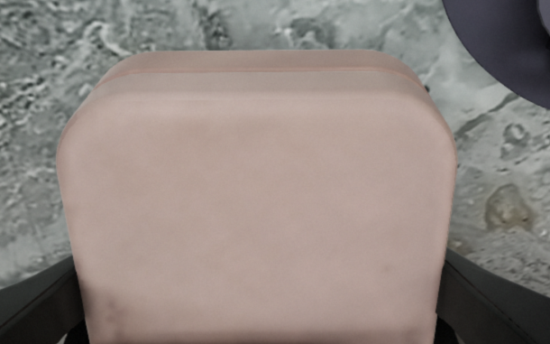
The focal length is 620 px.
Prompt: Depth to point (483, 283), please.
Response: 4.0 inches

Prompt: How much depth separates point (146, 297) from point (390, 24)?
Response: 1.5 inches

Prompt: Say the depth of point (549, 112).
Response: 6.3 inches

